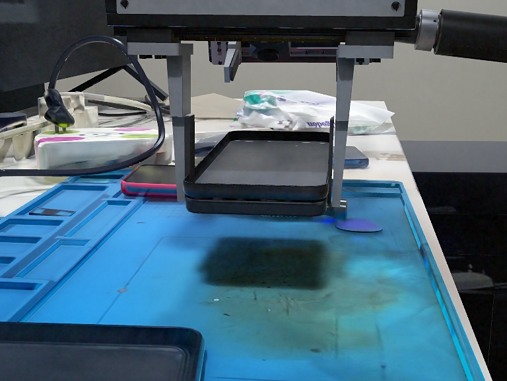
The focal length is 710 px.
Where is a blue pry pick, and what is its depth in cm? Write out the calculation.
Position in the image: (360, 225)
Opposite edges: (334, 225), (380, 225)
Span in the image = 380 - 334 = 46 px
Actual span ≈ 3.4 cm
Distance from the camera = focal length · actual span / span in the image = 710 · 3.4 / 46 = 52.5 cm
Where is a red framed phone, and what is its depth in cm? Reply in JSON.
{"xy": [138, 180], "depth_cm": 59.9}
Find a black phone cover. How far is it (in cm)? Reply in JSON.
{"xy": [255, 177], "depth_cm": 40.2}
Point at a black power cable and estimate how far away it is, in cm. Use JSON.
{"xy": [139, 158], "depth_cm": 64.7}
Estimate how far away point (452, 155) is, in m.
1.264
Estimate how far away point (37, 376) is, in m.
0.295
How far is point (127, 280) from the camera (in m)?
0.415
